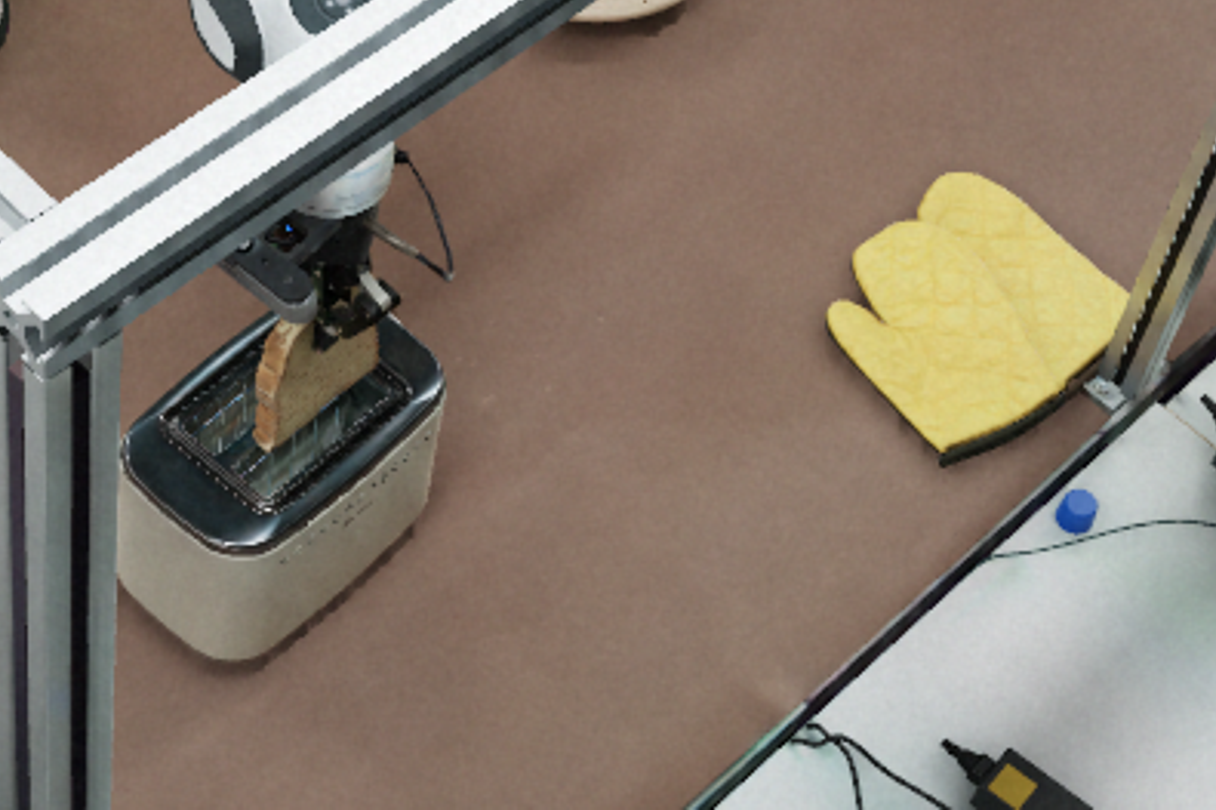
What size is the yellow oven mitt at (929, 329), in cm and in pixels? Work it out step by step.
Actual size ≈ 22.4 cm
Edge pixels: (862, 245), (1015, 437)
Size in the image = √((1015 − 862)² + (437 − 245)²) = 246 px
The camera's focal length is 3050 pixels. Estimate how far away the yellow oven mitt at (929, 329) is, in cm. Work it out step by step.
Depth = focal length × actual size ÷ size in the image = 3050 × 22.4 ÷ 246 = 277.7 cm
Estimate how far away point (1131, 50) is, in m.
2.932
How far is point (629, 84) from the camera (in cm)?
282.3
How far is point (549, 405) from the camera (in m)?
2.571
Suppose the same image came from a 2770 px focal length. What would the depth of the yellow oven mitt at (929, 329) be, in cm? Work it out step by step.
Depth = focal length × actual size ÷ size in the image = 2770 × 22.4 ÷ 246 = 252.2 cm
